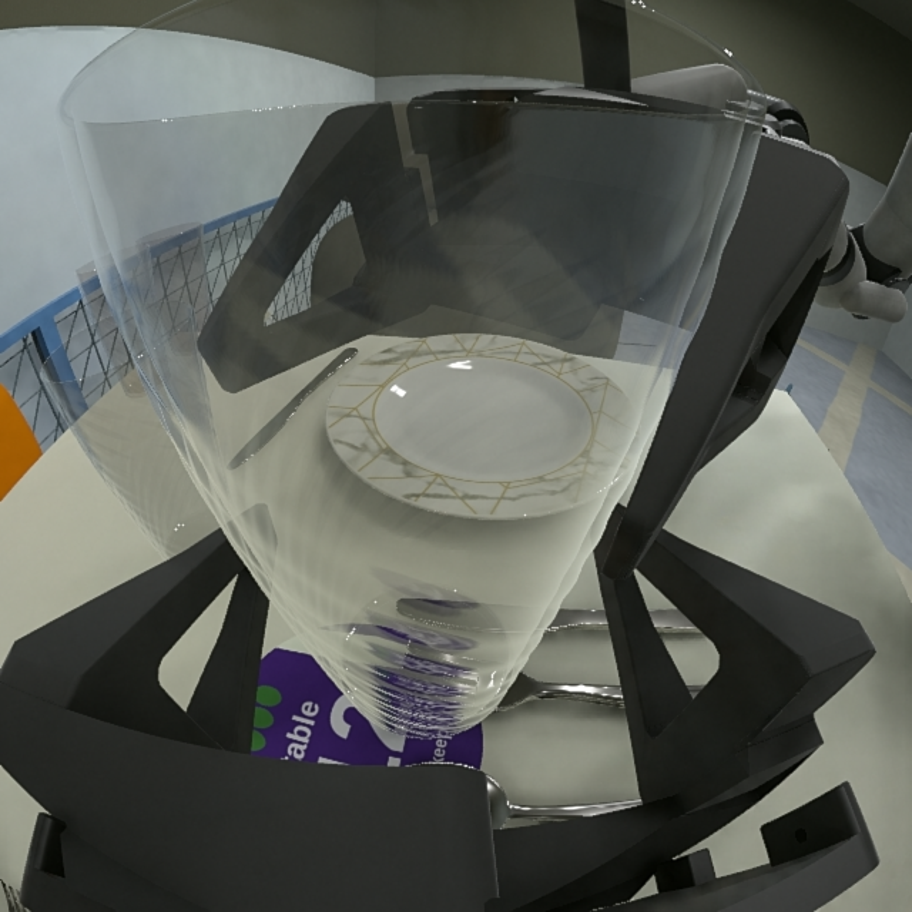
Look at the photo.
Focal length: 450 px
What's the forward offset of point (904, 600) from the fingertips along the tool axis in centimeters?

0.7

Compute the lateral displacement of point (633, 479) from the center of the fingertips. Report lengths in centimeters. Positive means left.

-14.9

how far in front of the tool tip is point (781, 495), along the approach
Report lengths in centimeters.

13.5

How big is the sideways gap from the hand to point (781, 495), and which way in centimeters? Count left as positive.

-28.8

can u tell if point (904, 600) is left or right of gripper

right

